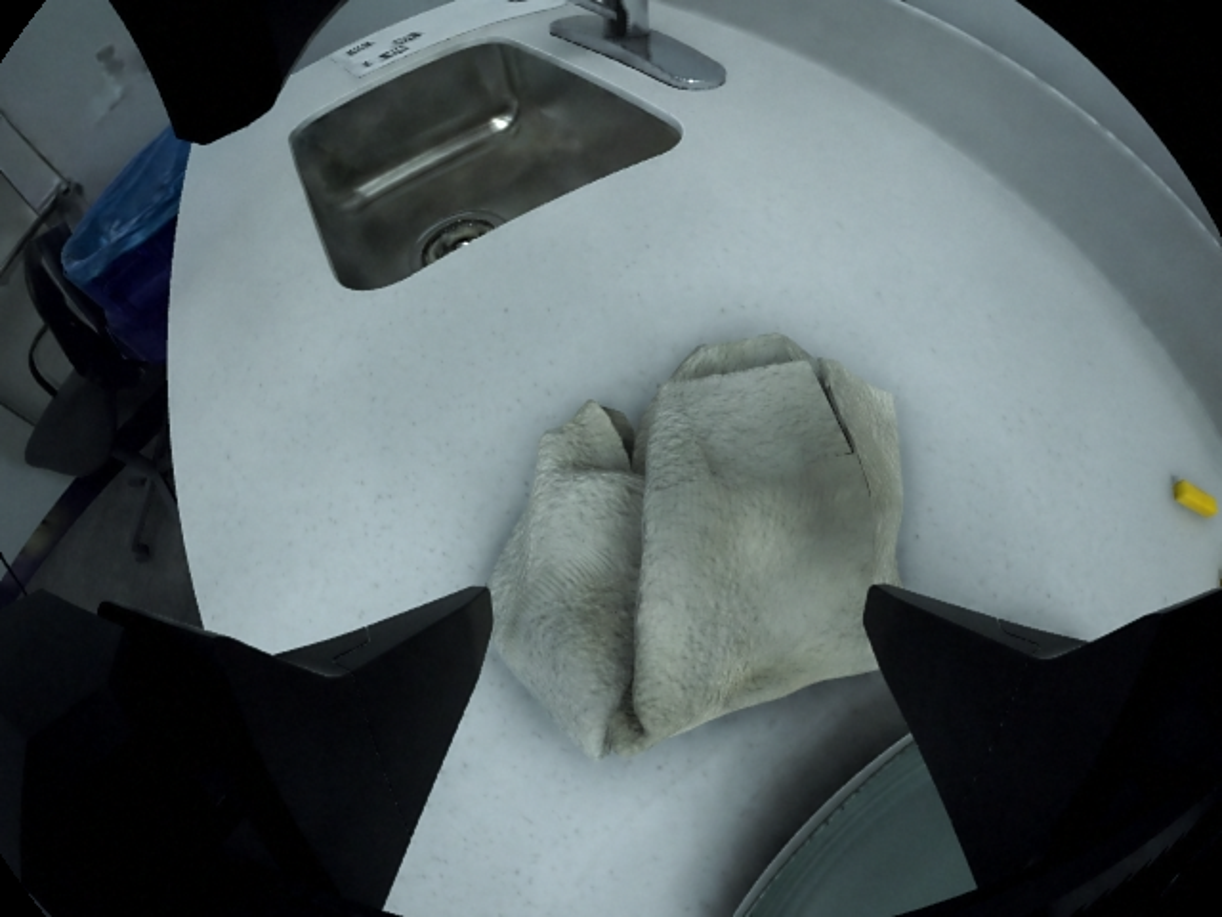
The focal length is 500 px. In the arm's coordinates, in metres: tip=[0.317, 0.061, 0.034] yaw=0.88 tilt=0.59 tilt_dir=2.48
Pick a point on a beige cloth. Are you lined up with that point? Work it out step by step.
Beige cloth: at (741, 597)
Spot straight below the gripper: (676, 624)
Error right in the picture ≈ 0.021 m
Error up in the picture ≈ 0.009 m
Picture right, in the arm's axes = (cos(yaw), sin(yaw)) = (cos(0.88), sin(0.88)) = (0.637, 0.771)
Picture up, in the arm's axes = (-sin(yaw), cos(yaw)) = (-0.771, 0.637)
Move = error right * picture right + error up * picture up = 0.021 * (0.637, 0.771) + 0.009 * (-0.771, 0.637) = (0.006, 0.022) m
Target = tip + move = (0.317, 0.061) + (0.006, 0.022) = (0.323, 0.083) m
Distance to move = sqrt(0.006^2 + 0.022^2) = 0.023 m
Lined up (within 0.02 m)? 0.023 >= 0.02, so no
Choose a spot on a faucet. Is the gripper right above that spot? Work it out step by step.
Faucet: at (680, 67)
Spot straight below the gripper: (676, 624)
Error right in the picture ≈ 0.028 m
Error up in the picture ≈ 0.419 m
Picture right, in the arm's axes = (cos(yaw), sin(yaw)) = (cos(0.88), sin(0.88)) = (0.637, 0.771)
Picture up, in the arm's axes = (-sin(yaw), cos(yaw)) = (-0.771, 0.637)
Move = error right * picture right + error up * picture up = 0.028 * (0.637, 0.771) + 0.419 * (-0.771, 0.637) = (-0.305, 0.288) m
Target = tip + move = (0.317, 0.061) + (-0.305, 0.288) = (0.012, 0.349) m
Distance to move = sqrt((-0.305)^2 + 0.288^2) = 0.419 m
Lined up (within 0.02 m)? 0.419 >= 0.02, so no
